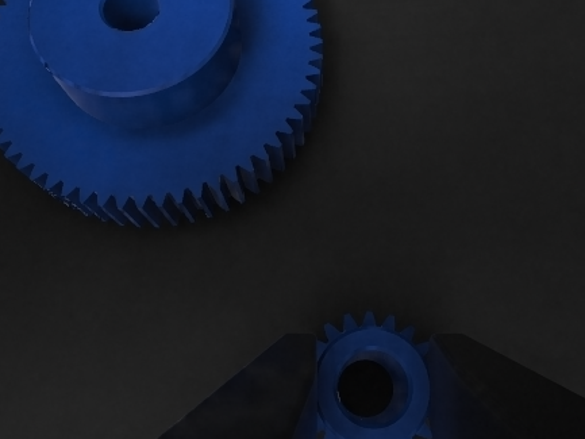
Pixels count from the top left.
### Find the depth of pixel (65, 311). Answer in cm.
9.3 cm.

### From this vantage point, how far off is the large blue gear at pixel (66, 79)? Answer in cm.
About 8.4 cm.

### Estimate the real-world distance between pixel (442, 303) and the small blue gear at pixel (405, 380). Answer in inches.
Close to 1.0 in.

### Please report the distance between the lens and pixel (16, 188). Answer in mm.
Depth: 102 mm.

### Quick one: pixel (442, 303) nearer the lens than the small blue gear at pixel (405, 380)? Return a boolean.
False

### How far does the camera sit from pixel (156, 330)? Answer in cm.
Maybe 9.2 cm.

